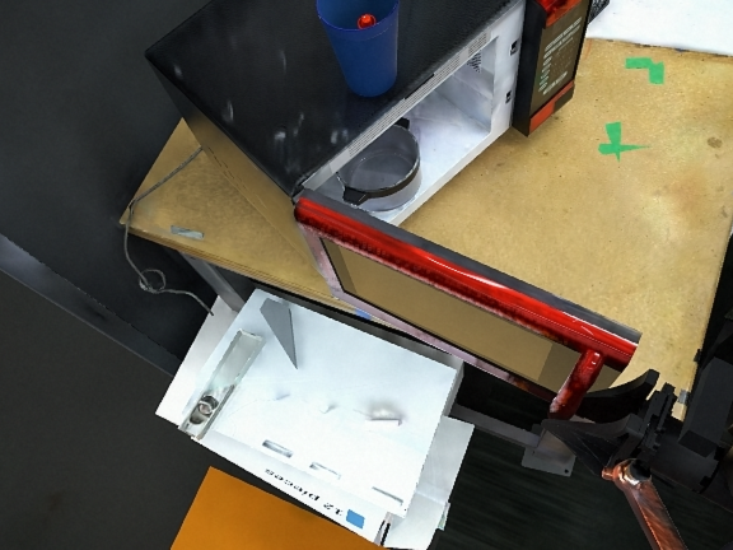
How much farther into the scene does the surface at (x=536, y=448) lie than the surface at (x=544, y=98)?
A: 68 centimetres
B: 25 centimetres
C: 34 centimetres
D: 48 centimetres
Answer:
D: 48 centimetres
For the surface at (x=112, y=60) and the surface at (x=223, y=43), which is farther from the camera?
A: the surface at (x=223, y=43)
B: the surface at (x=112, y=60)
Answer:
B: the surface at (x=112, y=60)
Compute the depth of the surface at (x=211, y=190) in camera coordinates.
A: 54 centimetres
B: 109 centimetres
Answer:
B: 109 centimetres
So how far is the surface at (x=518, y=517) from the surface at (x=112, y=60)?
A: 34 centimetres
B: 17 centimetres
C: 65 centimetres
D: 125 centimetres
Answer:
D: 125 centimetres
